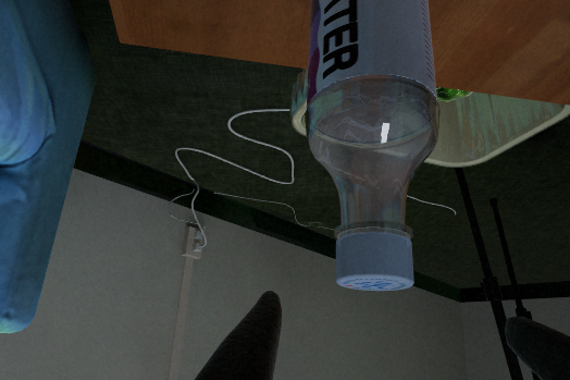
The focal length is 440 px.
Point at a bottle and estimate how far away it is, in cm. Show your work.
Location: (381, 155)
Edges: (305, 113), (439, 113)
Span in pixels = 439 - 305 = 134 px
Real span ≈ 6.1 cm
Depth = focal length × real span / span in pixels = 440 × 6.1 / 134 = 20.0 cm
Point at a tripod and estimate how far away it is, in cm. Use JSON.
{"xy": [487, 287], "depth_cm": 103.3}
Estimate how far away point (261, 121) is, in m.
1.350
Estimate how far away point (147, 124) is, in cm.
141.7
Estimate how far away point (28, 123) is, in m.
0.684
